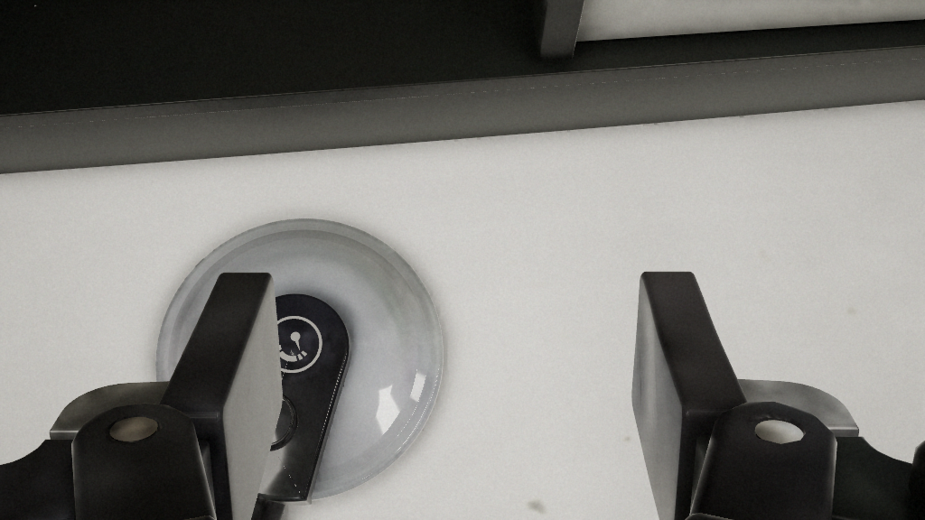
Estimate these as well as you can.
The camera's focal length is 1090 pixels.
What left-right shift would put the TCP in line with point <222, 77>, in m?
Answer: Left by 0.099 meters
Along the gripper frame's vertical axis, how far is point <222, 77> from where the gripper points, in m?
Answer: Down by 0.038 meters
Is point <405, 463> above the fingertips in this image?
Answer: No
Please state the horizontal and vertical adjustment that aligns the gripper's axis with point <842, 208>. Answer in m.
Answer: Right by 0.182 meters and down by 0.112 meters
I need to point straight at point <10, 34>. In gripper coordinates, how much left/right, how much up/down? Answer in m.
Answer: Left by 0.190 meters and down by 0.023 meters
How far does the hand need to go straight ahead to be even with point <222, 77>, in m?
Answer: Roughly 0.307 meters
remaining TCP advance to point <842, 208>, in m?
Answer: Roughly 0.348 meters
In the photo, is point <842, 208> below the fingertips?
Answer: No
